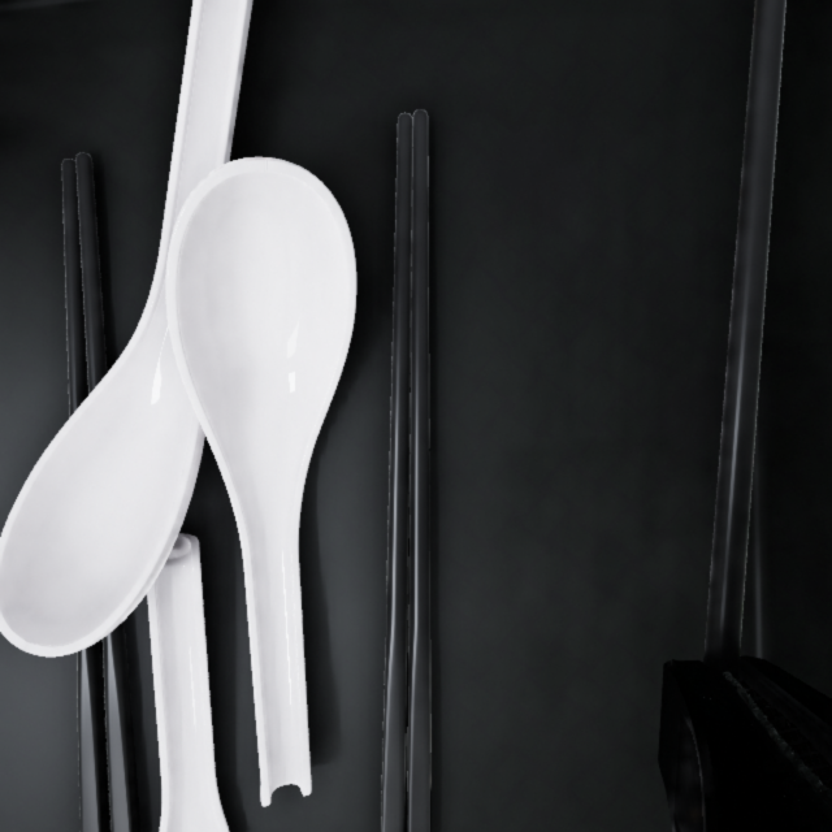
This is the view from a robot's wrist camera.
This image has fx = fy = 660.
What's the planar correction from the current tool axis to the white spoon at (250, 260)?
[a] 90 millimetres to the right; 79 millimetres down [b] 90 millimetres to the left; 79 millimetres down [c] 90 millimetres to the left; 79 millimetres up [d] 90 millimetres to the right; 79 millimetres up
c
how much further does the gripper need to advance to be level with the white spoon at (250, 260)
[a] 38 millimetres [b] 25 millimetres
a
